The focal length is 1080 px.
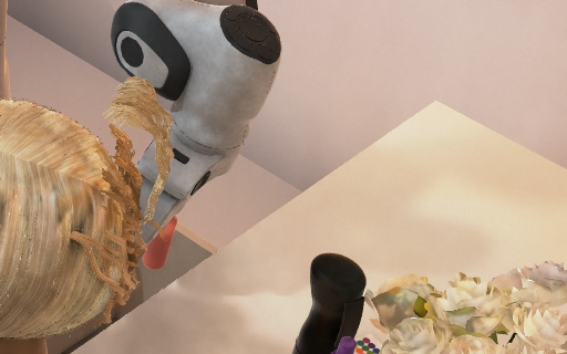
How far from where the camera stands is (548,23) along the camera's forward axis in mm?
2327

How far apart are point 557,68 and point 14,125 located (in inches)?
67.68

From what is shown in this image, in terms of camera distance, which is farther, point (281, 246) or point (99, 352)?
point (281, 246)

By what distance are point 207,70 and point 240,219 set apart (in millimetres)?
1736

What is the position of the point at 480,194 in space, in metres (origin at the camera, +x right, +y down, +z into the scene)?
(0.271, 0.024, 1.492)

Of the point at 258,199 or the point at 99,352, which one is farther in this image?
the point at 258,199

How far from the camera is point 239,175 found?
2.949 metres

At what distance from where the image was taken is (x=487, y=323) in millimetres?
1001

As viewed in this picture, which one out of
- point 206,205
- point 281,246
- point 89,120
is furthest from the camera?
point 89,120

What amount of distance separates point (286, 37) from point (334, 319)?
1.811 metres

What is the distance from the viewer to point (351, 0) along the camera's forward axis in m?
2.608

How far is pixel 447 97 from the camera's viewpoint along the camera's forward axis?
255.1cm

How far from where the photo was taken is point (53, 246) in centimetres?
82.6

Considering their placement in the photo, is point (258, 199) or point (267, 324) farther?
point (258, 199)

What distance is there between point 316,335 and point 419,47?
5.232 ft

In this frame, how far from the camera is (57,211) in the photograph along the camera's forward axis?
2.703 feet

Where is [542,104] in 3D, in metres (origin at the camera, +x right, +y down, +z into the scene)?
(0.576, -0.162, 2.411)

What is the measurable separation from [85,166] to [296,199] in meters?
0.575

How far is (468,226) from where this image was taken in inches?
56.13

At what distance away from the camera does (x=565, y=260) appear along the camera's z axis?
1.406 metres

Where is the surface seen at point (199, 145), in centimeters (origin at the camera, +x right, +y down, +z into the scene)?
(-8.7, -3.3, 112.5)

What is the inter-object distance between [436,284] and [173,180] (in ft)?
1.261

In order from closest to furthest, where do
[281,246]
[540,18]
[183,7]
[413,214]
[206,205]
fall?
[183,7], [281,246], [413,214], [540,18], [206,205]
